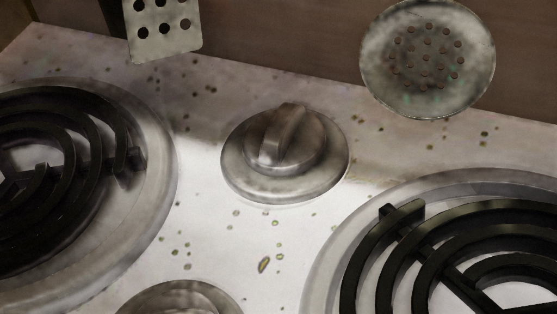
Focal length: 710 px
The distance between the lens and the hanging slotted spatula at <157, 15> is 25.1 cm.
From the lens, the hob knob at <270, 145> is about 28.3 cm away.
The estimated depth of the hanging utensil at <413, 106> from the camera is 23.1 cm.
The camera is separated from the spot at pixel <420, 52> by 22.3 cm.
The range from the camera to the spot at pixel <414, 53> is 22.3 cm.
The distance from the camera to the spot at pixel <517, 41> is 27.4 cm.
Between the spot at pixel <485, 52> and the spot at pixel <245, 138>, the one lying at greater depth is the spot at pixel <245, 138>.
